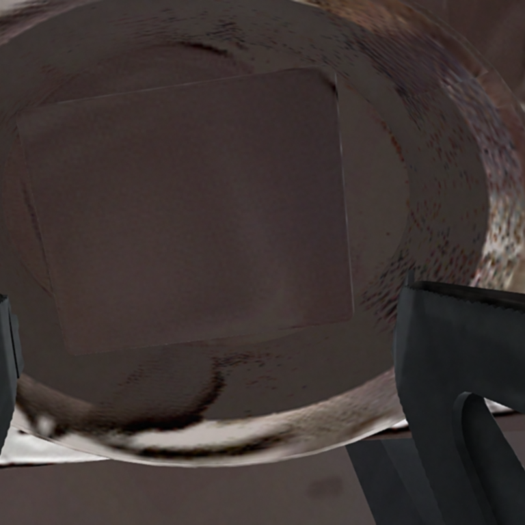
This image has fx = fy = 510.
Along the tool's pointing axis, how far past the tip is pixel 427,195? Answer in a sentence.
The along-axis distance from the fingertips to pixel 427,195 works out to 0.134 m.

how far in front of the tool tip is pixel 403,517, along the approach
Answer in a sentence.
To be level with pixel 403,517, the gripper must still advance 0.209 m.

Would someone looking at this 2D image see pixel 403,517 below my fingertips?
Yes.

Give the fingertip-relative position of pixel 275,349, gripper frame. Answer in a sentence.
Seen from the gripper's frame, the fingertips reach pixel 275,349 by moving 0.027 m right, 0.085 m down and 0.130 m forward.

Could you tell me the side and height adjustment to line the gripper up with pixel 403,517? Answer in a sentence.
The gripper is lined up with pixel 403,517 once it moves 0.139 m right and 0.278 m down.

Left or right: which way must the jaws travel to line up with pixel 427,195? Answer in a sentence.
Relative to the gripper, pixel 427,195 is on the right.

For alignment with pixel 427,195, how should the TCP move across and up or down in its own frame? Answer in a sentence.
To line the gripper up with pixel 427,195 in its own frame, it should move 0.086 m right and 0.016 m down.

